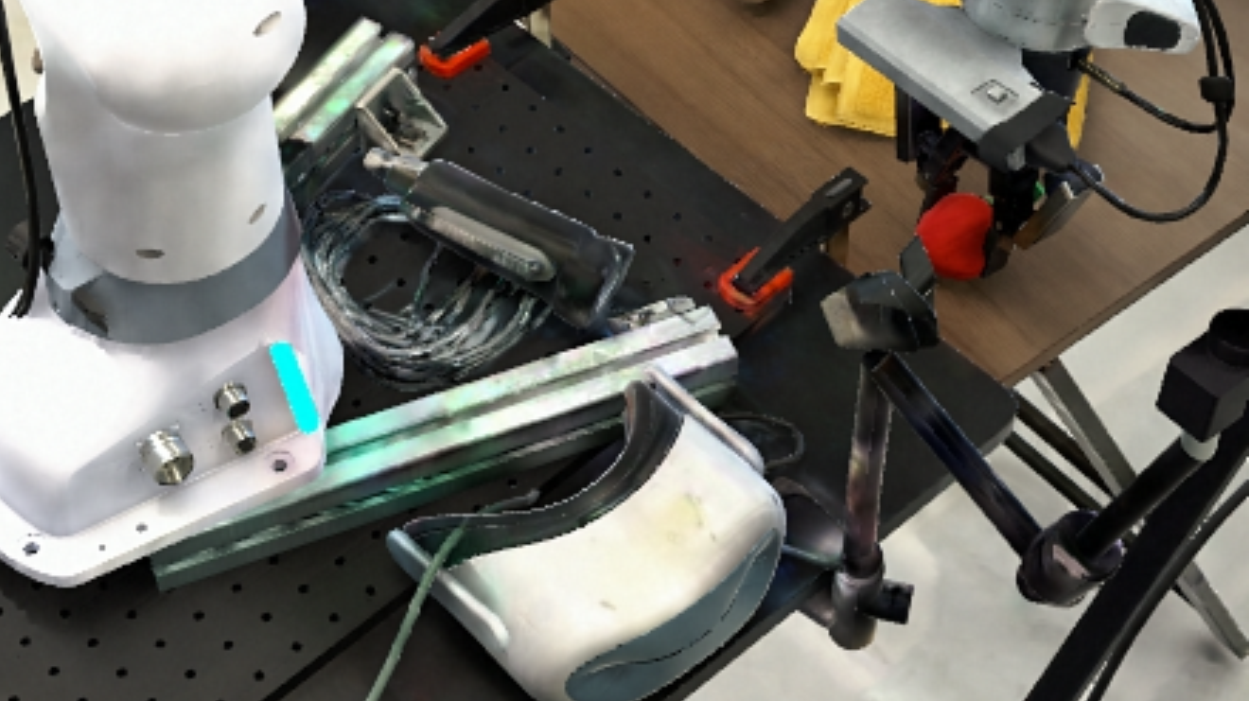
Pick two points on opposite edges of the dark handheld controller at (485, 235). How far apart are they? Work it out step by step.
Physical size ≈ 4.3 cm
Edges: (473, 260), (507, 192)
Apparent size = √((507 − 473)² + (260 − 192)²) = 76 px
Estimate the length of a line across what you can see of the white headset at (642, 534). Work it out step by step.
Physical size ≈ 17.6 cm
Edges: (479, 641), (760, 459)
Apparent size = √((760 − 479)² + (641 − 459)²) = 335 px
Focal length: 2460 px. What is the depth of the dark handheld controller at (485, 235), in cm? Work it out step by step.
Distance from the camera = focal length × physical size / apparent size = 2460 × 4.3 / 76 = 139.2 cm
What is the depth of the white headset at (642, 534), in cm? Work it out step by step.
Distance from the camera = focal length × physical size / apparent size = 2460 × 17.6 / 335 = 129.2 cm
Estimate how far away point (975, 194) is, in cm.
155.2
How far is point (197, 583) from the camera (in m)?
1.295
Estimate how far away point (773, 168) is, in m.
1.573
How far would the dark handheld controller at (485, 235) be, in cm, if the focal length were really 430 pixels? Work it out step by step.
Distance from the camera = focal length × physical size / apparent size = 430 × 4.3 / 76 = 24.3 cm
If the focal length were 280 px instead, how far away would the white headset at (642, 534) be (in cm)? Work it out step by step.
Distance from the camera = focal length × physical size / apparent size = 280 × 17.6 / 335 = 14.7 cm
